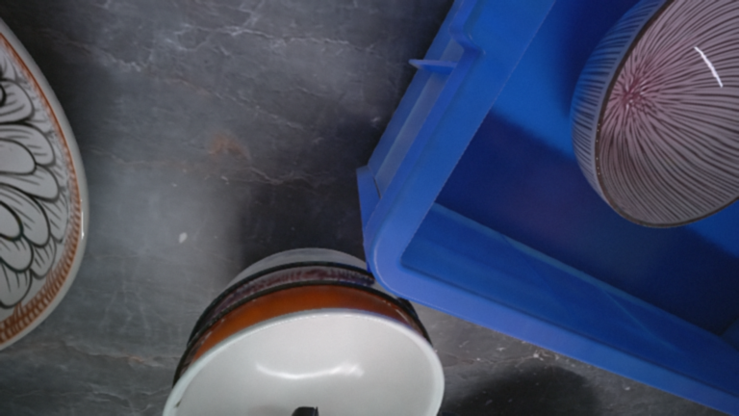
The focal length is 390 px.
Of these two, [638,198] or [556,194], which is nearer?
[638,198]

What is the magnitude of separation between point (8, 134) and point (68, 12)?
0.06 metres

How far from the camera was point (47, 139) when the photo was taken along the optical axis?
0.559ft

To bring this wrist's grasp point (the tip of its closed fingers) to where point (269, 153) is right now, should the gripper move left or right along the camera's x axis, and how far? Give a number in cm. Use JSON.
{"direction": "left", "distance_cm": 5.4}

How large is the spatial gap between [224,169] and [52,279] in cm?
9.1

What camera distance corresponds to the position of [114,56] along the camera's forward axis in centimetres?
17.8

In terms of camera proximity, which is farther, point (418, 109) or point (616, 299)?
point (616, 299)

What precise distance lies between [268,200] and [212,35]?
8.6 centimetres

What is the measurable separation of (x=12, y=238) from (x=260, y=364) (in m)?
0.14

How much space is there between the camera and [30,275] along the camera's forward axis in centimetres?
19.0

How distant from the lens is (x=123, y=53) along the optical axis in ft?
0.58

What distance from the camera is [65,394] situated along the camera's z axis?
24.4 cm

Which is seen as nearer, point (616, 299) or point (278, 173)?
point (278, 173)

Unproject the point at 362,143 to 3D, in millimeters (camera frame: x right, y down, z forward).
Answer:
(-4, -35, 214)

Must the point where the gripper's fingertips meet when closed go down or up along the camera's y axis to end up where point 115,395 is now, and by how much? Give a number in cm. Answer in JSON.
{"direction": "down", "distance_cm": 6.5}

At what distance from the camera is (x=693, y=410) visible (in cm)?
37.5

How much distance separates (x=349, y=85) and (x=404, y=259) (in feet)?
0.35

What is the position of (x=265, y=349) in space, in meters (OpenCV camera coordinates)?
(-0.053, 0.072, 0.199)

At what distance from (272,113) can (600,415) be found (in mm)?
379

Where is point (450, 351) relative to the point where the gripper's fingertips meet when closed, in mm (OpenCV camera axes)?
(58, 52, 195)

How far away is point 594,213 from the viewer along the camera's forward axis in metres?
0.25

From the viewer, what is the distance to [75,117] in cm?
18.5

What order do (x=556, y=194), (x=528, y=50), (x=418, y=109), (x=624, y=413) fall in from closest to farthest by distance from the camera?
(x=418, y=109), (x=528, y=50), (x=556, y=194), (x=624, y=413)

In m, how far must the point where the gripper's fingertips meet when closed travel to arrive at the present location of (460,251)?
0.09

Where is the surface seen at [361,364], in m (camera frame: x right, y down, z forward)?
(-0.004, 0.086, 0.215)

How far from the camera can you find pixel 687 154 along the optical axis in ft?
0.69

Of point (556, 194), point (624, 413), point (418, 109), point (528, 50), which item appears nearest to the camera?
point (418, 109)
